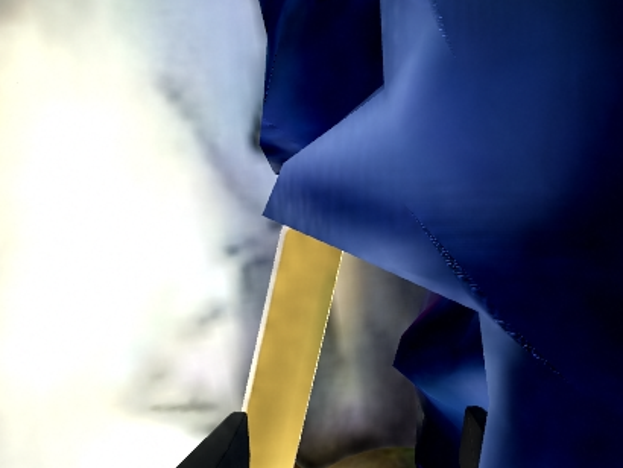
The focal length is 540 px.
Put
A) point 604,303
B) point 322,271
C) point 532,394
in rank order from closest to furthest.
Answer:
1. point 604,303
2. point 532,394
3. point 322,271

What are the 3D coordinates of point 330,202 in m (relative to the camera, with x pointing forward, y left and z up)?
(0.052, -0.002, 0.003)

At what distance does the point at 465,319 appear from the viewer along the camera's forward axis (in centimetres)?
14.4

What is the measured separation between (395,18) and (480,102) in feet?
0.063

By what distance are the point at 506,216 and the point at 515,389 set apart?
25 mm

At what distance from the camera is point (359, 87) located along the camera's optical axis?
137 mm

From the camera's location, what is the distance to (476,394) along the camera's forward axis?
0.132 metres

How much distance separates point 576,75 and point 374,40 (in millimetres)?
95

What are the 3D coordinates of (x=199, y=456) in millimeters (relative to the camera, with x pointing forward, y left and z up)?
(89, 18, -36)

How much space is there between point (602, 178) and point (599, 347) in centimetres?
1.3

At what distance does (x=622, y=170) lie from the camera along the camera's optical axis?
3.6 centimetres

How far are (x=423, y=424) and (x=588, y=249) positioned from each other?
150mm

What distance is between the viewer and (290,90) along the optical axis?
0.461 ft

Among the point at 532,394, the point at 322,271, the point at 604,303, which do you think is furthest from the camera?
the point at 322,271

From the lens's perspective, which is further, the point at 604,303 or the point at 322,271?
the point at 322,271

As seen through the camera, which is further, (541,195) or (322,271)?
(322,271)

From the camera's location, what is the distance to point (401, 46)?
0.064 metres

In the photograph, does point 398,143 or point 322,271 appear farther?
point 322,271

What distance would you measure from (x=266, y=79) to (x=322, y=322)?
0.237ft

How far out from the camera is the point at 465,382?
0.130 m

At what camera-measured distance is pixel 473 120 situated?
1.98 inches

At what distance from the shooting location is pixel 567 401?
54mm

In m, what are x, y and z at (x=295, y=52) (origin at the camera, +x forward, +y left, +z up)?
(0.141, 0.004, 0.047)
